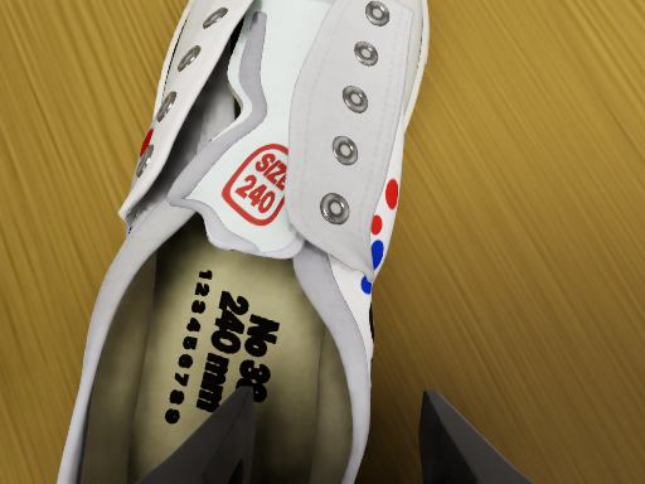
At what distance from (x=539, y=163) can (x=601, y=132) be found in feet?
0.085

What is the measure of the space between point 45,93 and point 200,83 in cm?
12.1

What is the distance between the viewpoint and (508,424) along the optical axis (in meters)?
0.163

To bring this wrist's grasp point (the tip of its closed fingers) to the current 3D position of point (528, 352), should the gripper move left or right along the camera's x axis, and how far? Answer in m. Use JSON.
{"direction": "right", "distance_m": 0.068}

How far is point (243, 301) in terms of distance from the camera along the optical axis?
6.37 inches

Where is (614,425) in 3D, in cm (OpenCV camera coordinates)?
(9.8, 6.2, 16.0)

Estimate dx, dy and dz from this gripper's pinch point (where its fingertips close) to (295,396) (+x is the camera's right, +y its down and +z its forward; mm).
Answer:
(-12, 12, 46)

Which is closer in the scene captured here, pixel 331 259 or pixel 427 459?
pixel 427 459

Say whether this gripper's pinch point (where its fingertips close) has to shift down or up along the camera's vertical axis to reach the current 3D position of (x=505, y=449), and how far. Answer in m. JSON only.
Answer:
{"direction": "down", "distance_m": 0.032}

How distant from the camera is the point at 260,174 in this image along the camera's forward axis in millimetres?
121

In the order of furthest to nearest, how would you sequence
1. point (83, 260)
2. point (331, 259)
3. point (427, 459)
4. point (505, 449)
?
point (83, 260), point (505, 449), point (331, 259), point (427, 459)

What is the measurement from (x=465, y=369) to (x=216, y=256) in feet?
0.313

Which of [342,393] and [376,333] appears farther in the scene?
[376,333]

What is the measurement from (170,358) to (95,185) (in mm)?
78

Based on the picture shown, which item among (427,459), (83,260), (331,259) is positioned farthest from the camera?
(83,260)

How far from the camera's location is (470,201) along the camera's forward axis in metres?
0.178

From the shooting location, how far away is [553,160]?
0.178 metres

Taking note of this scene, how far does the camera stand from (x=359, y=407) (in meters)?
0.115

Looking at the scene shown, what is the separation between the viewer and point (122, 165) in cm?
18.9

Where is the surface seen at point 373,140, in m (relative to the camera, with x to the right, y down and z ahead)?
(0.014, -0.028, 0.134)

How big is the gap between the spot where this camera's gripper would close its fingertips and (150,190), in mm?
70

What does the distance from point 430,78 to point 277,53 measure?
0.077 m

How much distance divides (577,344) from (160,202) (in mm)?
144

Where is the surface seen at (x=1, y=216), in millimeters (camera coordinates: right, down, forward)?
(-127, -10, 189)

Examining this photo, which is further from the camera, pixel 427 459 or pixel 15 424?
pixel 15 424

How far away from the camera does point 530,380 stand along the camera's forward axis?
0.541ft

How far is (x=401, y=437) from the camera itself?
6.46 inches
